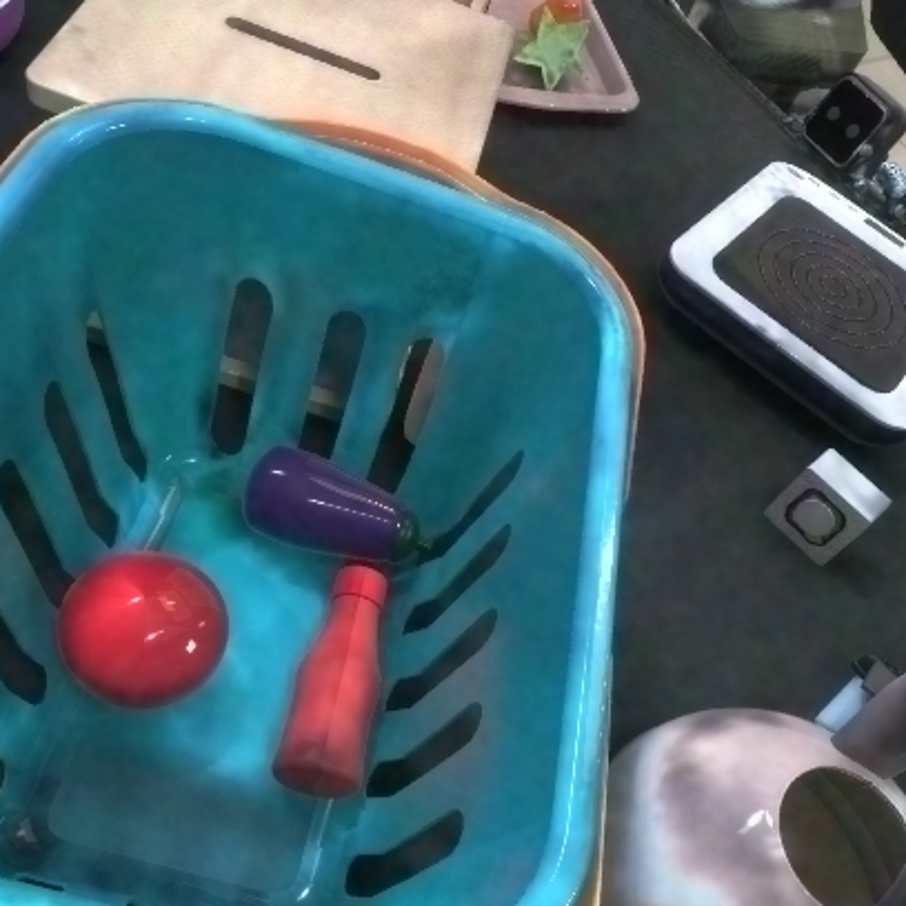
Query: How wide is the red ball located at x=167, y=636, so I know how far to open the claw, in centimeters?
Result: Close to 5.2 cm.
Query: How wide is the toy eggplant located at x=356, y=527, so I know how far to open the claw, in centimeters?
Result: Close to 3.2 cm.
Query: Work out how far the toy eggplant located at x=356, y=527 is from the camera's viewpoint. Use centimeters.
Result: Estimated at 33.6 cm.
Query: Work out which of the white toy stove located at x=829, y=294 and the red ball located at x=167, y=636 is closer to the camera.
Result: The red ball is the nearer one.
